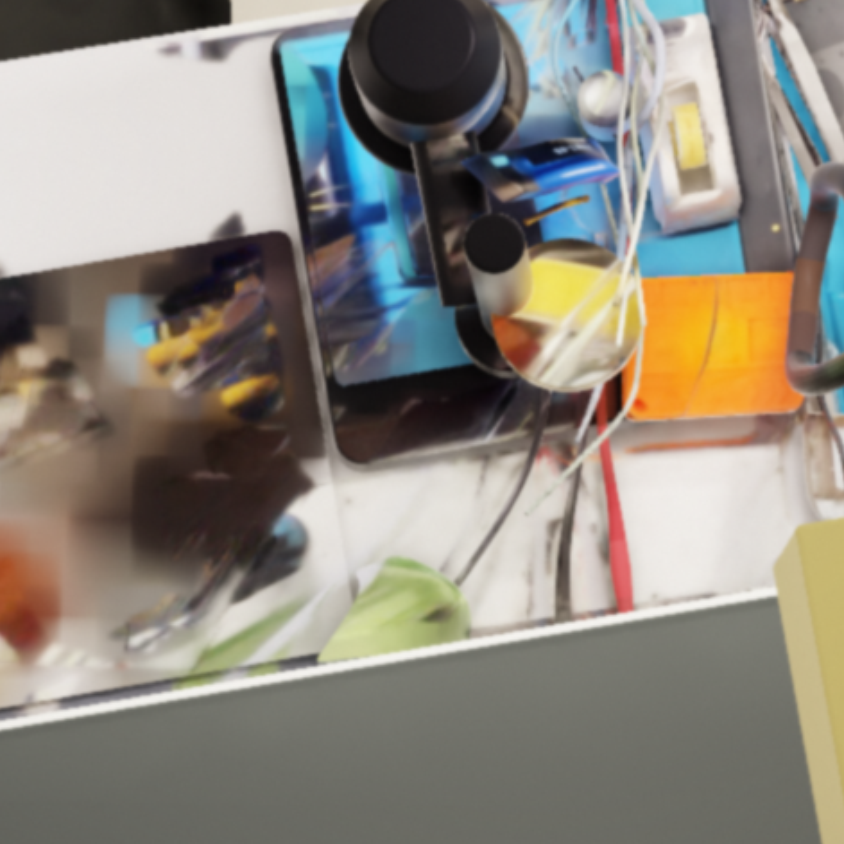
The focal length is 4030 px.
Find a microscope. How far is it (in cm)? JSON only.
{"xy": [418, 77], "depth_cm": 227.5}
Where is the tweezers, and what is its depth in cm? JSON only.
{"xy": [805, 151], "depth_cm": 252.3}
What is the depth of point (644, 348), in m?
2.477
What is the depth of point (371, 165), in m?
2.509
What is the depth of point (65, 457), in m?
2.519
